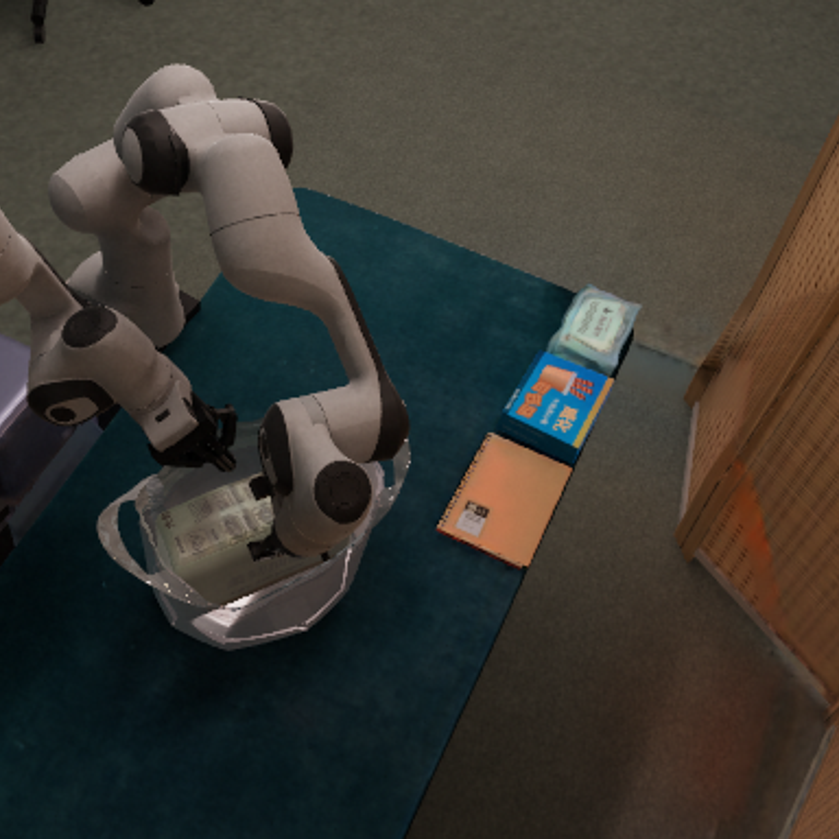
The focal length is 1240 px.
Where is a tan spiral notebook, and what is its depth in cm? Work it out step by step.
Position in the image: (492, 505)
Edges: (463, 480), (548, 520)
Size in pixels = √((548 - 463)² + (520 - 480)²) = 94 px
Real size ≈ 14.9 cm
Depth = focal length × real size / size in pixels = 1240 × 14.9 / 94 = 196.6 cm
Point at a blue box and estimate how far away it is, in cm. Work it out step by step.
Position in the image: (558, 427)
Edges: (517, 386), (593, 422)
Size in pixels = √((593 - 517)² + (422 - 386)²) = 84 px
Real size ≈ 13.9 cm
Depth = focal length × real size / size in pixels = 1240 × 13.9 / 84 = 205.2 cm
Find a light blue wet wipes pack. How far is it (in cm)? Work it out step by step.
Position in the image: (586, 328)
Edges: (564, 315), (624, 341)
Size in pixels = √((624 - 564)² + (341 - 315)²) = 65 px
Real size ≈ 11.4 cm
Depth = focal length × real size / size in pixels = 1240 × 11.4 / 65 = 217.5 cm
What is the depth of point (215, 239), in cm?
146.6
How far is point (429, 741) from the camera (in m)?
1.739
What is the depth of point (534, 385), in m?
2.078
